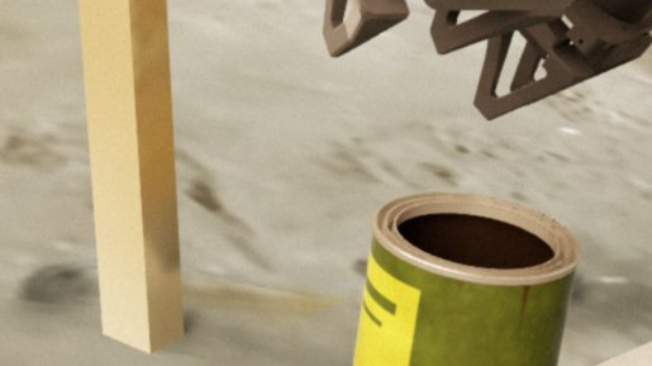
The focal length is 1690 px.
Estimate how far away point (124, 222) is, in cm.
87.8
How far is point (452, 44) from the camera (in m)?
0.761
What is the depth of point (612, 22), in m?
0.914
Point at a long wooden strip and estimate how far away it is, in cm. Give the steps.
Location: (143, 180)
Edge pixels: (87, 122), (172, 118)
Span in pixels = sqrt((172 - 87)^2 + (122 - 118)^2) = 85 px
Actual span: about 4.3 cm
Distance from the camera = focal length * actual span / span in pixels = 1690 * 4.3 / 85 = 85.5 cm
